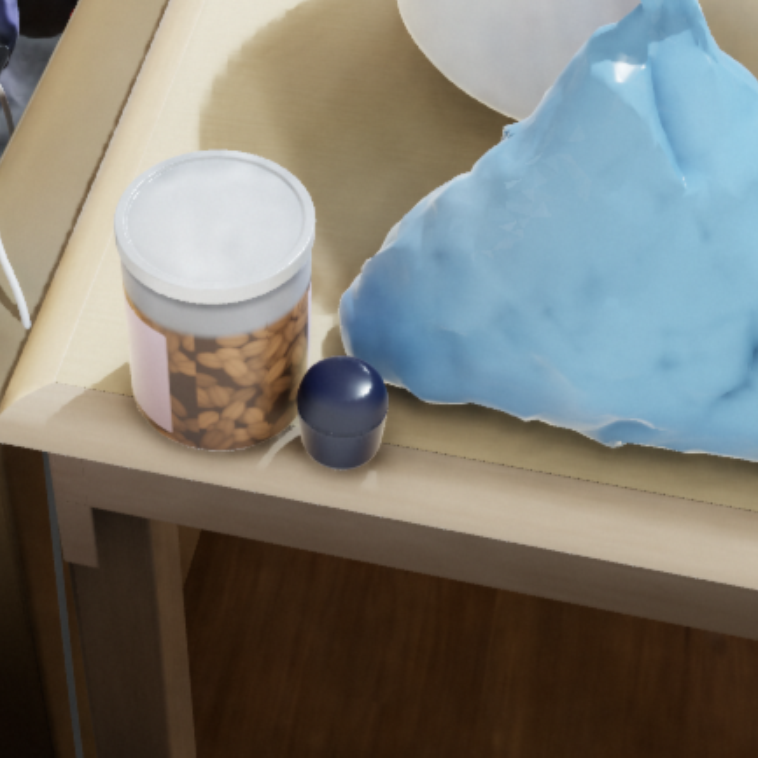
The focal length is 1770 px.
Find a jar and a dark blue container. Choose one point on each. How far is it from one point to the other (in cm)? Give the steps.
Jar: at (233, 366), depth ≈ 78.2 cm
Dark blue container: at (331, 400), depth ≈ 78.5 cm
Difference across the image ≈ 4.6 cm
Depth difference = 78.5 - 78.2 = 0.3 cm
Straight-line distance = √(difference across the image² + depth difference²) = √(4.6² + 0.3²) = 4.6 cm
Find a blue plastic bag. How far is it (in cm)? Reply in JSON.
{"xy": [510, 287], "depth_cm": 77.7}
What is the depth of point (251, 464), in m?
0.827
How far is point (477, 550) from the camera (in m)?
0.850
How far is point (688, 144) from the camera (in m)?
0.735
